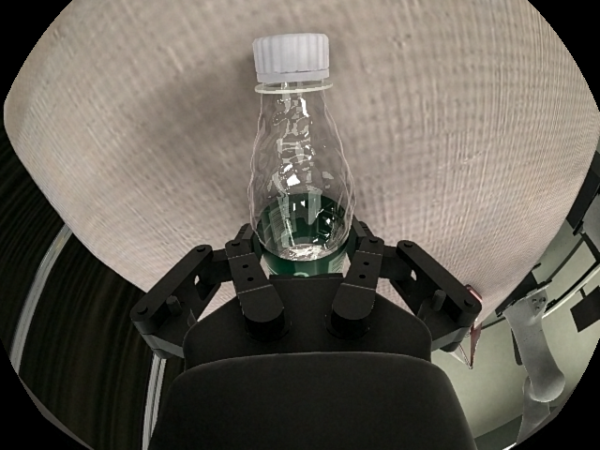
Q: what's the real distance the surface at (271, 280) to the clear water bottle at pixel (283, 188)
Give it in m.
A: 0.038 meters
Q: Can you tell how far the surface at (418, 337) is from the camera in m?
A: 0.056 meters
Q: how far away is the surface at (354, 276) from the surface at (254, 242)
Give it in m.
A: 0.065 meters
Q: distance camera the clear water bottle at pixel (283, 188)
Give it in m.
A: 0.090 meters
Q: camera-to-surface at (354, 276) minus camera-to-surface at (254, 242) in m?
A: -0.046 meters
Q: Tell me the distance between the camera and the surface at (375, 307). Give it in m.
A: 0.070 meters
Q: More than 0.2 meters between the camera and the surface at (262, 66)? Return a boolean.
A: false
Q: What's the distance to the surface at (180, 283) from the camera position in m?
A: 0.081 meters
